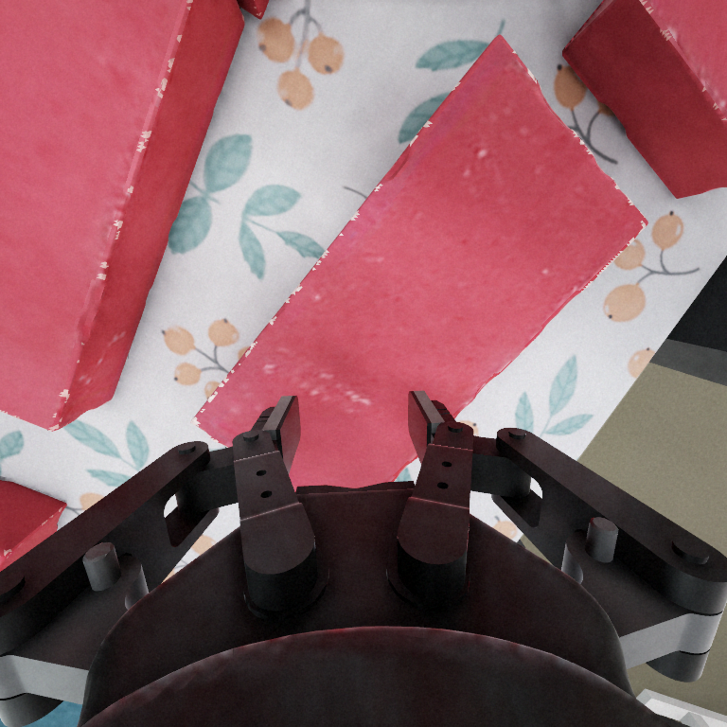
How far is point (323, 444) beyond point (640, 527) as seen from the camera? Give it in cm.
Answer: 12.1 centimeters
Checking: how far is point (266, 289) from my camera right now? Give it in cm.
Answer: 21.2 centimeters
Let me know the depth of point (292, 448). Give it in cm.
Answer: 13.7 centimeters
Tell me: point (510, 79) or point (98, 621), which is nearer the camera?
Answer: point (98, 621)
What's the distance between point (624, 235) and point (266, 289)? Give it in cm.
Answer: 19.9 centimeters
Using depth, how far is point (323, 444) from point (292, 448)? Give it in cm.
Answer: 5.4 centimeters
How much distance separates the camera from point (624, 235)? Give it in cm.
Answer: 16.6 centimeters
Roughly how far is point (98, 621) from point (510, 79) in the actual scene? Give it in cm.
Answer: 22.1 centimeters
